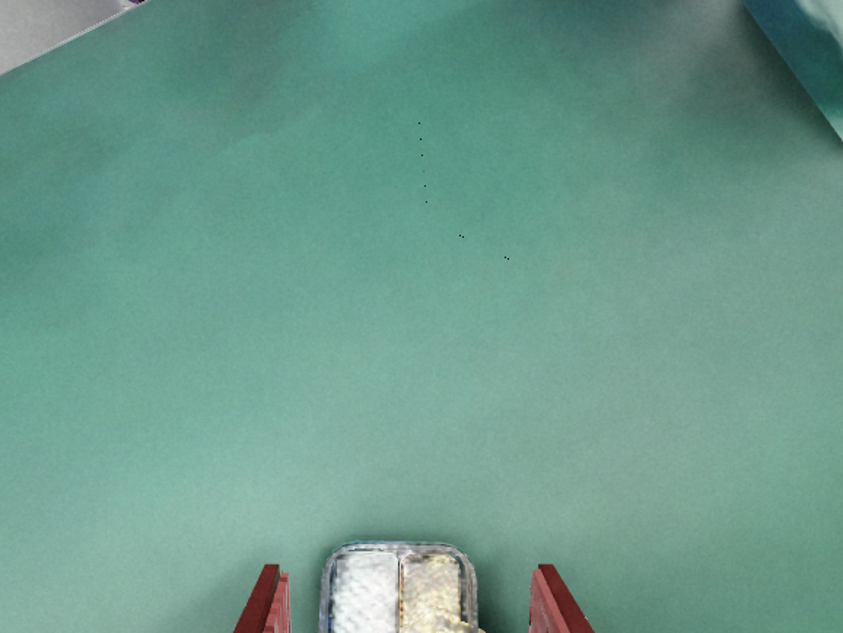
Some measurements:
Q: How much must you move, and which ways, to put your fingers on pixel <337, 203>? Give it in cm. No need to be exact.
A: Left 2 cm, up 11 cm, forward 7 cm
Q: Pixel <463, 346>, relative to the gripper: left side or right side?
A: Right
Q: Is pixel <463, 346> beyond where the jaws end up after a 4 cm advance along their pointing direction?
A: Yes
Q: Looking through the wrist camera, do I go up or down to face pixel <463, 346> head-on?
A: Up
